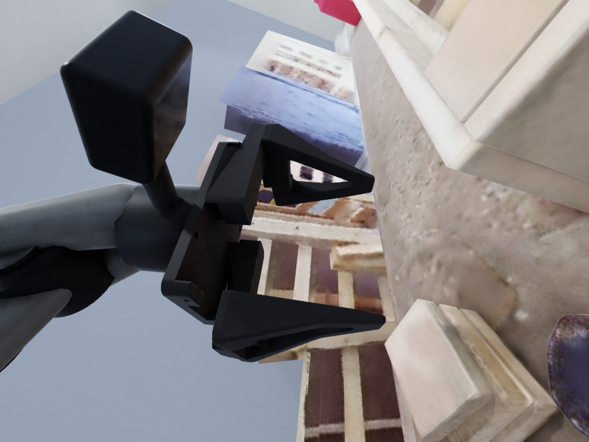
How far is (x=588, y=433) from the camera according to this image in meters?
0.133

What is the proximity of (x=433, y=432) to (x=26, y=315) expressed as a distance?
0.278 metres

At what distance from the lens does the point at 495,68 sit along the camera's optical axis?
5.43 inches

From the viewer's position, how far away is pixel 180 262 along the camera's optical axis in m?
0.120

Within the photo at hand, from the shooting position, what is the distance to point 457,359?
195mm

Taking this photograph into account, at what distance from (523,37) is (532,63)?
0.065ft

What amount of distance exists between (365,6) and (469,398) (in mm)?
510

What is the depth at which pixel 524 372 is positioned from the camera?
0.189 meters

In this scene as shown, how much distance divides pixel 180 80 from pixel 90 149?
0.038m

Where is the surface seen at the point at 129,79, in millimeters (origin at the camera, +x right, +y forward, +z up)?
(-45, 72, 39)

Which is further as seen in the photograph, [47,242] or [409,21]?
[409,21]

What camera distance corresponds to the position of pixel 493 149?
0.145m

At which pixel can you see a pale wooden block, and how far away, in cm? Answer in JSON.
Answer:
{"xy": [449, 391], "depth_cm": 19.3}

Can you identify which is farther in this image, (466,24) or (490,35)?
(466,24)

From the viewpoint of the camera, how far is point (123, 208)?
0.480 ft

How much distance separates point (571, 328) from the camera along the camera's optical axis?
14.8cm

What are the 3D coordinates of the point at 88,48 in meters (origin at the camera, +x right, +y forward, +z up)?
(-0.056, 0.072, 0.047)

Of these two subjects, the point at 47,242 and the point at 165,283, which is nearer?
the point at 165,283
